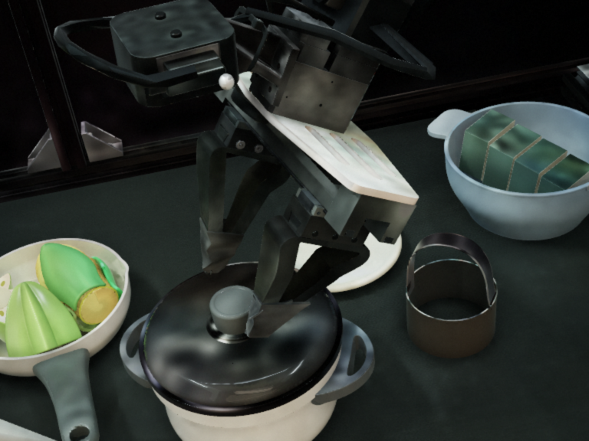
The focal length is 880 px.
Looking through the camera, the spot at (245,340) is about 48 centimeters away.
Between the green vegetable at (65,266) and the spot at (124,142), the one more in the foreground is the green vegetable at (65,266).
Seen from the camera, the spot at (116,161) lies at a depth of 74 centimeters.
